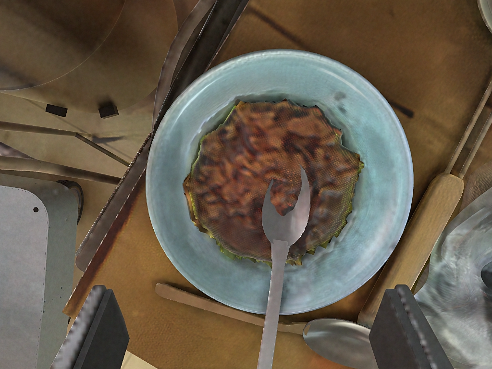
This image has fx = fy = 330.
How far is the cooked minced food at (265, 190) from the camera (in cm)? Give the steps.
Actual size ≈ 12.4 cm
Endpoints: (215, 239), (334, 124)
Size in the image = √((334 - 215)² + (239 - 124)²) = 165 px
Depth = focal length × actual size / size in the image = 330 × 12.4 / 165 = 24.8 cm
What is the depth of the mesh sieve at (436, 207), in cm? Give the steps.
Actual size ≈ 2.5 cm
Endpoints: (421, 199), (450, 215)
Size in the image = √((450 - 421)² + (215 - 199)²) = 33 px
Depth = focal length × actual size / size in the image = 330 × 2.5 / 33 = 25.0 cm
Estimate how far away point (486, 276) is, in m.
0.264
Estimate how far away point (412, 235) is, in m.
0.267
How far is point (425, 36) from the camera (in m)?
0.256
